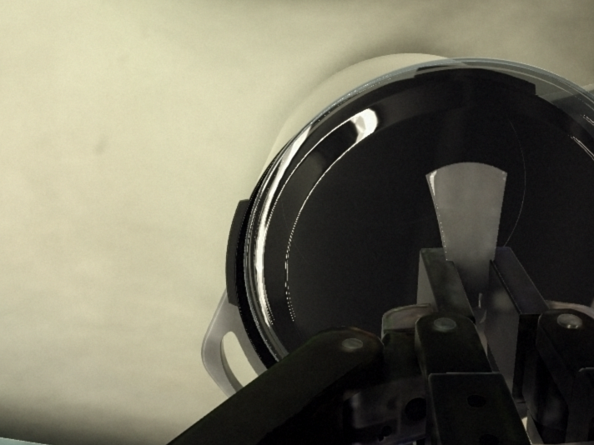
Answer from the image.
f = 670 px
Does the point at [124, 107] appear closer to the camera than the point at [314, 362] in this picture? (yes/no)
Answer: no
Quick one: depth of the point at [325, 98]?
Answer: 7.5 inches
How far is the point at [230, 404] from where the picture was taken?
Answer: 4.2 inches
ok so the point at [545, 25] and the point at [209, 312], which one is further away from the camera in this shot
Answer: the point at [209, 312]
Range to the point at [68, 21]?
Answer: 9.6 inches
